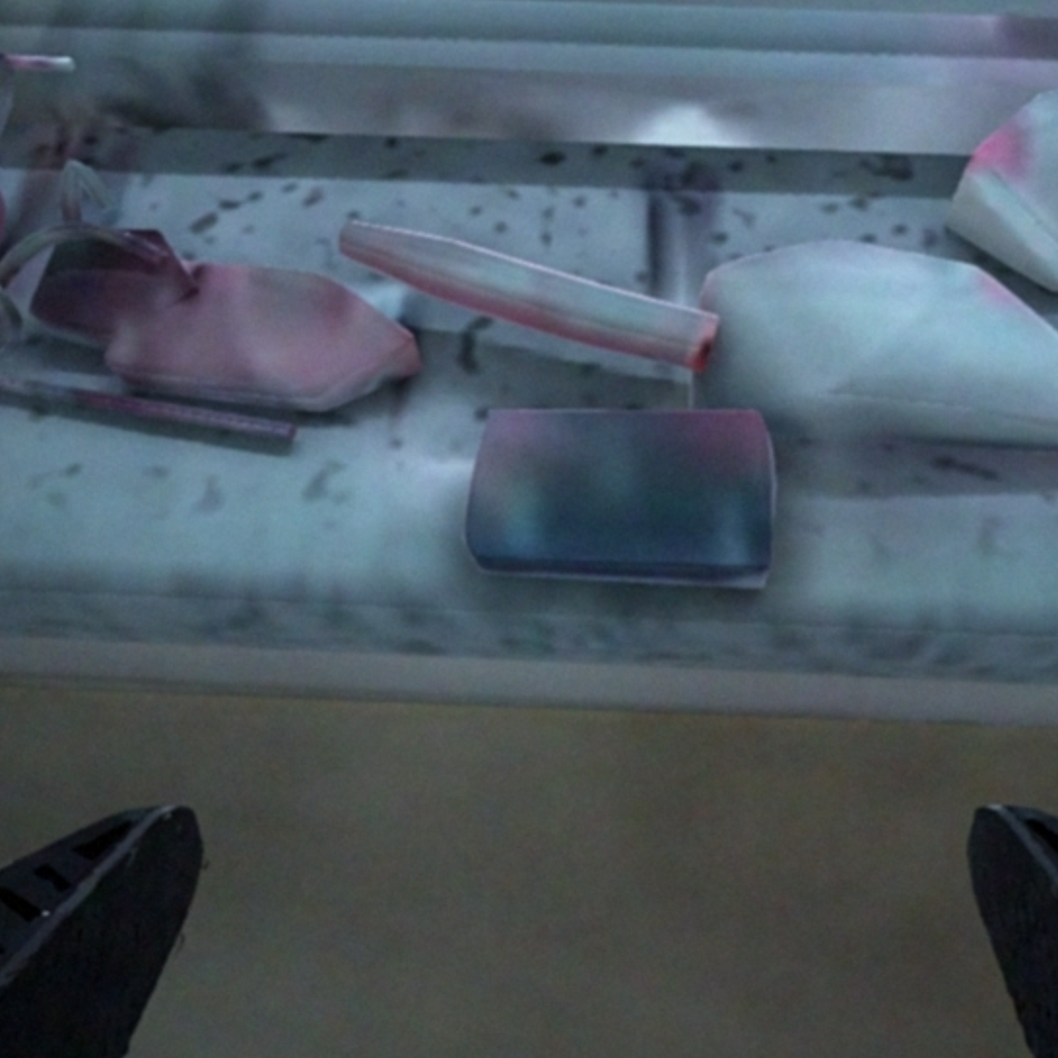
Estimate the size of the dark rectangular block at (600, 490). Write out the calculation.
Real size ≈ 5.7 cm
Opposite edges: (470, 484), (774, 500)
Size in pixels = sqrt((774 - 470)^2 + (500 - 484)^2) = 304 px
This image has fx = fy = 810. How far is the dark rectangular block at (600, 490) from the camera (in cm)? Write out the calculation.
Depth = focal length * real size / size in pixels = 810 * 5.7 / 304 = 15.2 cm
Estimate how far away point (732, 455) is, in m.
0.153
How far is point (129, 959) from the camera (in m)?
0.072
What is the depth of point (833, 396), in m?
0.157
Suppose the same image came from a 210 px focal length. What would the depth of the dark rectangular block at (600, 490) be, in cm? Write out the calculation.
Depth = focal length * real size / size in pixels = 210 * 5.7 / 304 = 3.9 cm
